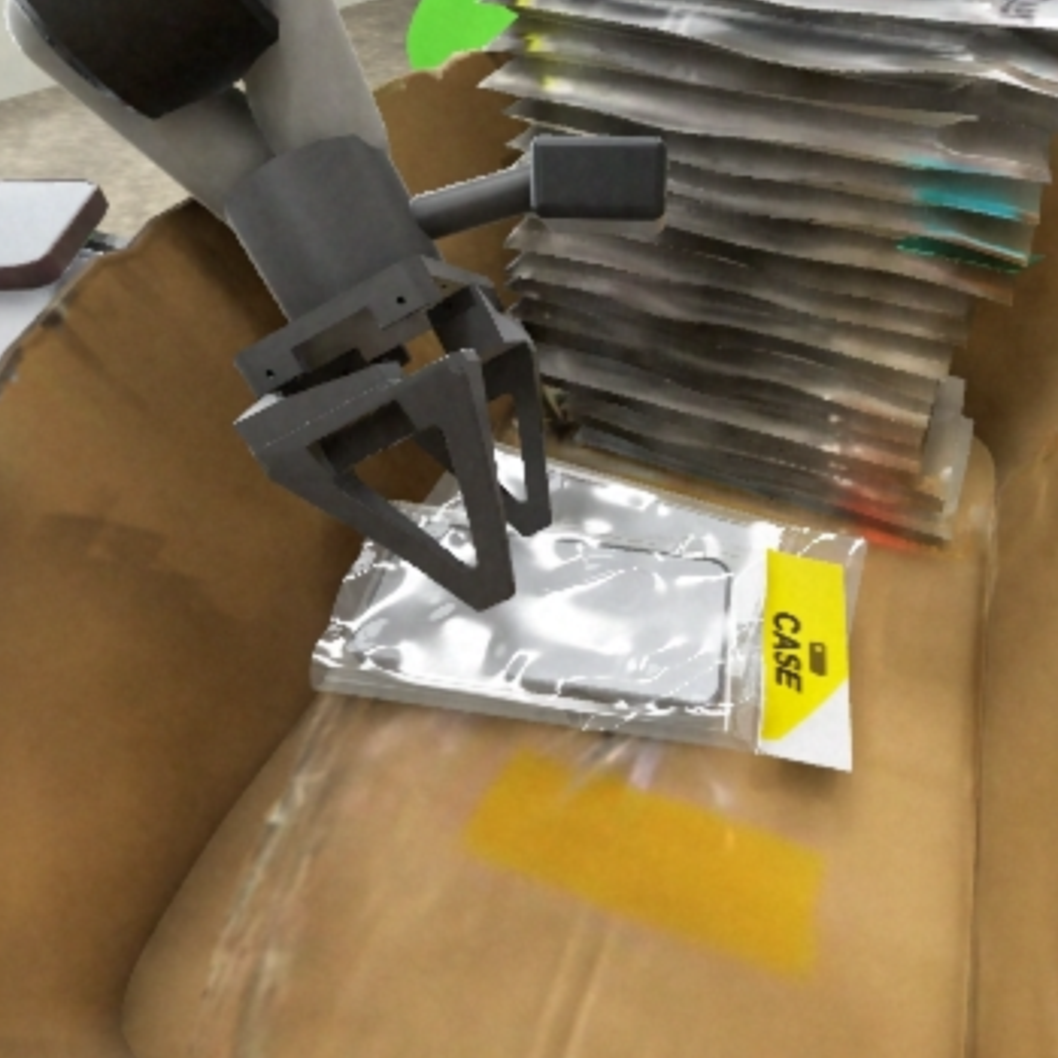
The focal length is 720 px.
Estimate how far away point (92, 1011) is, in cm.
22.8
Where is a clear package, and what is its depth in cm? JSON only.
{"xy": [595, 616], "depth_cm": 30.0}
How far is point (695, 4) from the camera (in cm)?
24.2
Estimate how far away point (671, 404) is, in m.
0.360
